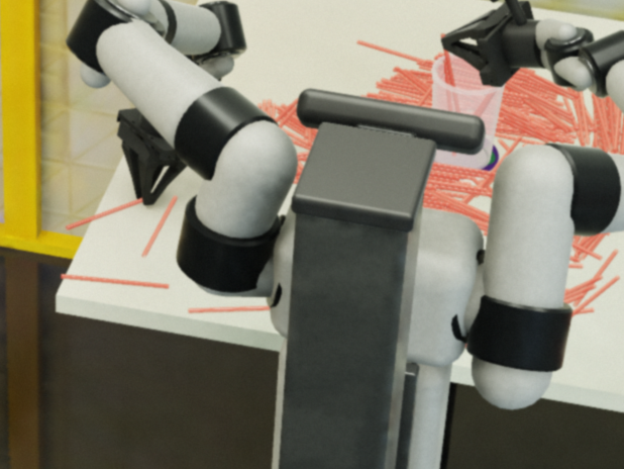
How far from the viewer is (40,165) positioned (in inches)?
158.35

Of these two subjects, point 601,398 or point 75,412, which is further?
point 75,412

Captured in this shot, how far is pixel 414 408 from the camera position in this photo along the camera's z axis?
2408 mm

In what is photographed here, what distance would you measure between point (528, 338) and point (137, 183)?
2.418 feet

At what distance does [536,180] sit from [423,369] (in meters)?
0.232

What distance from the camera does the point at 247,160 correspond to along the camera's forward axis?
2295mm

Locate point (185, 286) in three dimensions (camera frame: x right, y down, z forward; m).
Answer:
(-0.146, 0.060, 2.797)

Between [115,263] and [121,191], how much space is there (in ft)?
0.475

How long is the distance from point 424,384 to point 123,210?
638 mm

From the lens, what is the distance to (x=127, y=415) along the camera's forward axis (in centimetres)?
376.0

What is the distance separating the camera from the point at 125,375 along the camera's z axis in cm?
383.9

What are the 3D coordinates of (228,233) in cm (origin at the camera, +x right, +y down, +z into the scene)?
(-8.1, 0.0, 234.7)

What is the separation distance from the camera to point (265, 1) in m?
3.322

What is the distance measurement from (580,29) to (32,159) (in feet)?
4.650

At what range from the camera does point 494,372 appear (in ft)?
7.690

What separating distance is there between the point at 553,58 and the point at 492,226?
1.639 feet

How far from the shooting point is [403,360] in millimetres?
2296

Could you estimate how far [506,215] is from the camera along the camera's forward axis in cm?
232.0

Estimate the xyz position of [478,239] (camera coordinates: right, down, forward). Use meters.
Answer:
(0.163, 0.004, 2.386)
